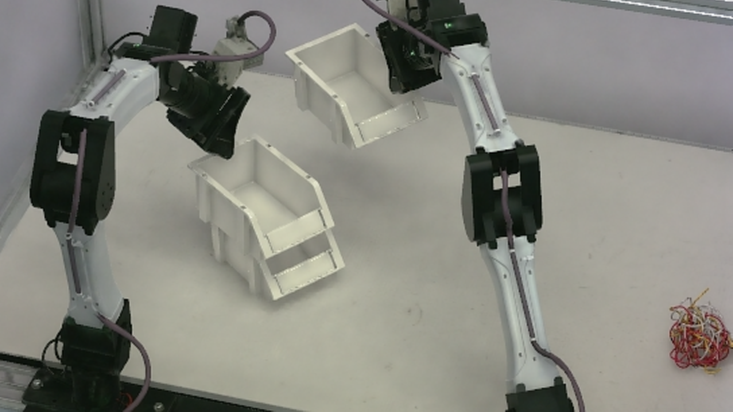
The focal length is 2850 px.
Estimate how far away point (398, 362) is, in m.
3.856
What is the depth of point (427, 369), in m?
3.843
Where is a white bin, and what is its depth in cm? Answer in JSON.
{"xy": [244, 210], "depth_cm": 387.0}
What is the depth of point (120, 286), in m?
3.998
